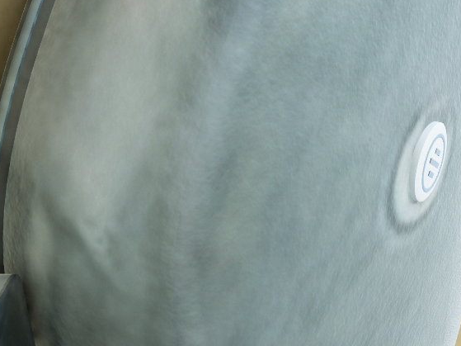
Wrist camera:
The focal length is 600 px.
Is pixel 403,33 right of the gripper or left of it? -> right
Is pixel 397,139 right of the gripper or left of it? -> right
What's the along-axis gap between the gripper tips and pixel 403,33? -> 0.025 meters
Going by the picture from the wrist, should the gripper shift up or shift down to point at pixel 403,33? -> up
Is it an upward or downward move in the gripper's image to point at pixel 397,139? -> up
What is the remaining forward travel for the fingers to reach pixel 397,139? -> 0.023 meters
